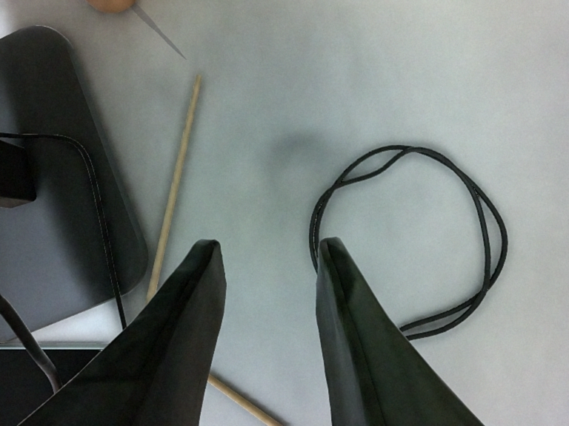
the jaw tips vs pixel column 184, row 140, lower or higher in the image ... lower
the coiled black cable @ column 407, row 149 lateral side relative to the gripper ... right
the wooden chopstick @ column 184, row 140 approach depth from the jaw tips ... 15 cm
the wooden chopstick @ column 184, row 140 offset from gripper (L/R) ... 7 cm left
